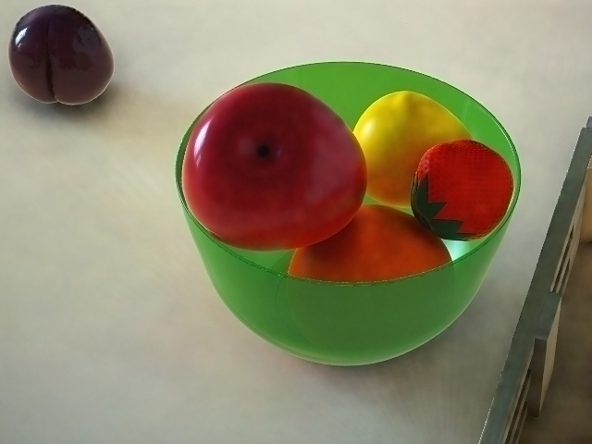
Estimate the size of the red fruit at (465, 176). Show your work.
True span ≈ 4.6 cm
Endpoints: (444, 239), (477, 141)
Apparent span = √((477 - 444)² + (239 - 141)²) = 103 px
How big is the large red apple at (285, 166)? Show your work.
True span ≈ 7.9 cm
Endpoints: (182, 166), (367, 166)
Apparent span = 367 - 182 = 185 px
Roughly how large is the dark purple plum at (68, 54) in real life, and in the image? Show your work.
True span ≈ 5.3 cm
Endpoints: (7, 54), (112, 54)
Apparent span = 112 - 7 = 105 px
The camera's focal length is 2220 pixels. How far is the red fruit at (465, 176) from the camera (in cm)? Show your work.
Depth = focal length × true span / apparent span = 2220 × 4.6 / 103 = 99.1 cm
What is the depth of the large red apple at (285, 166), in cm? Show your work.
Depth = focal length × true span / apparent span = 2220 × 7.9 / 185 = 94.8 cm
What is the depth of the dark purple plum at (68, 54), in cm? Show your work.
Depth = focal length × true span / apparent span = 2220 × 5.3 / 105 = 112.1 cm
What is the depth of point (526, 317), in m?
0.96
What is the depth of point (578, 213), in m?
1.03
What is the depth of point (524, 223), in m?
1.09
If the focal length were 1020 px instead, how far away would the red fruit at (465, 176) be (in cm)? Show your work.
Depth = focal length × true span / apparent span = 1020 × 4.6 / 103 = 45.6 cm
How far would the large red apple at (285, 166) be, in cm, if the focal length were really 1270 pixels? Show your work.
Depth = focal length × true span / apparent span = 1270 × 7.9 / 185 = 54.2 cm
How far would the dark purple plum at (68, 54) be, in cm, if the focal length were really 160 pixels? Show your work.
Depth = focal length × true span / apparent span = 160 × 5.3 / 105 = 8.1 cm
